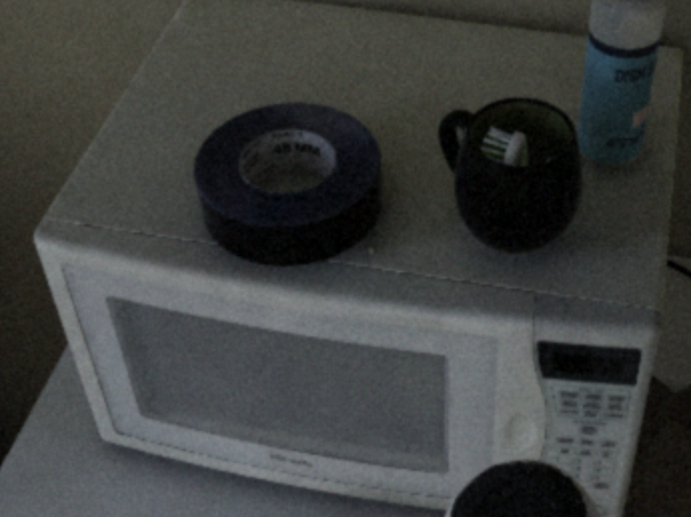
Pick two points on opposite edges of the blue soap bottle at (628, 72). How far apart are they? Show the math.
True size ~ 5.9 cm
Endpoints: (585, 66), (653, 76)
Apparent size = sqrt((653 - 585)**2 + (76 - 66)**2) = 69 px
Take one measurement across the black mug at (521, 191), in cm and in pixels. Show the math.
True size ~ 12.6 cm
Endpoints: (499, 100), (536, 251)
Apparent size = sqrt((536 - 499)**2 + (251 - 100)**2) = 155 px
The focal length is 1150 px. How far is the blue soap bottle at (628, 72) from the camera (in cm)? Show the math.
Distance = focal length * true size / apparent size = 1150 * 5.9 / 69 = 98.3 cm
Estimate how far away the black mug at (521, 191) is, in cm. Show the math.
Distance = focal length * true size / apparent size = 1150 * 12.6 / 155 = 93.5 cm
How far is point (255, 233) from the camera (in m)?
0.923
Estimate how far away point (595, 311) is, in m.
0.918
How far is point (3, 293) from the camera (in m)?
1.676
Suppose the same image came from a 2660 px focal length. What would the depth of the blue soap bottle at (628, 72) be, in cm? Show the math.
Distance = focal length * true size / apparent size = 2660 * 5.9 / 69 = 227.4 cm
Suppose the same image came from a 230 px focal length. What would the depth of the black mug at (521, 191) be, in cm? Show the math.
Distance = focal length * true size / apparent size = 230 * 12.6 / 155 = 18.7 cm
